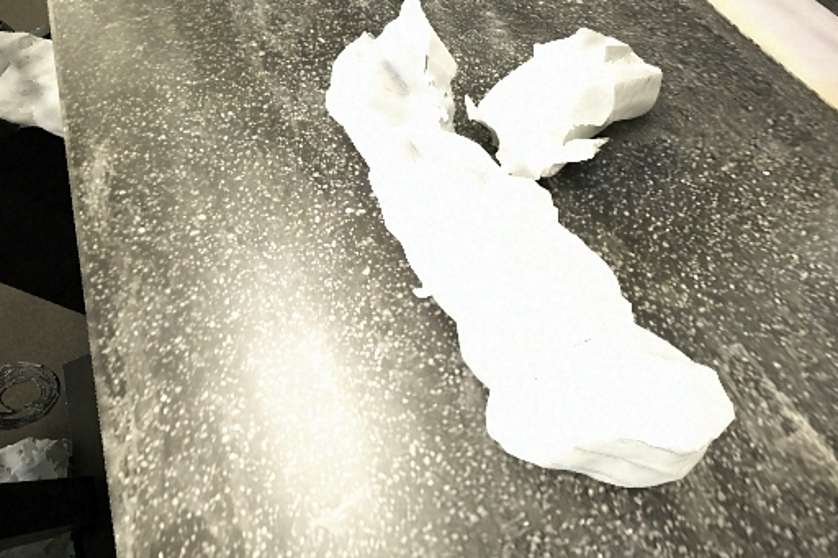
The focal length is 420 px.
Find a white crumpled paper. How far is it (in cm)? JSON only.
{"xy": [596, 81], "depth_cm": 21.6}
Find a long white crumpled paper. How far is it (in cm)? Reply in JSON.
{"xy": [630, 378], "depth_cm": 13.9}
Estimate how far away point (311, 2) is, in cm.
33.3
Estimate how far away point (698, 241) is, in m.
0.245
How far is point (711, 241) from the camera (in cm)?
24.5
